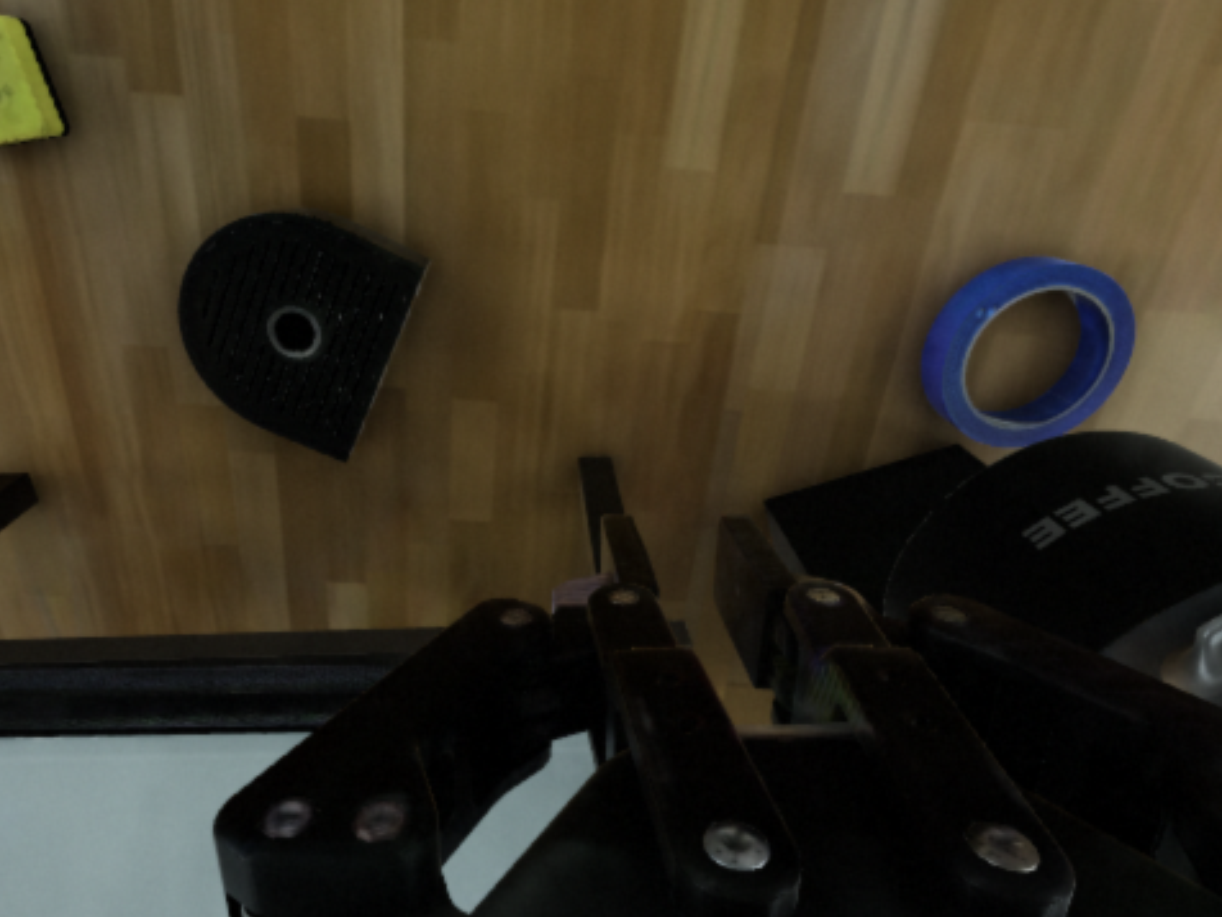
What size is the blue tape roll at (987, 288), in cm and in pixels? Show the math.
Real size ≈ 10.7 cm
Edges: (964, 285), (1092, 413)
Apparent size = √((1092 - 964)² + (413 - 285)²) = 181 px
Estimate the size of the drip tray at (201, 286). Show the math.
Real size ≈ 10.1 cm
Edges: (190, 284), (379, 361)
Apparent size = √((379 - 190)² + (361 - 284)²) = 204 px
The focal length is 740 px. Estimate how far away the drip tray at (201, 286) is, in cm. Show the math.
Depth = focal length · real size / apparent size = 740 · 10.1 / 204 = 36.6 cm
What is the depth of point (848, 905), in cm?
7.2
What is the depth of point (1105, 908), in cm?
7.1
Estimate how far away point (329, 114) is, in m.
0.37
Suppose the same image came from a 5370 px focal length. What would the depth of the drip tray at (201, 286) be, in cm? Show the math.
Depth = focal length · real size / apparent size = 5370 · 10.1 / 204 = 265.9 cm
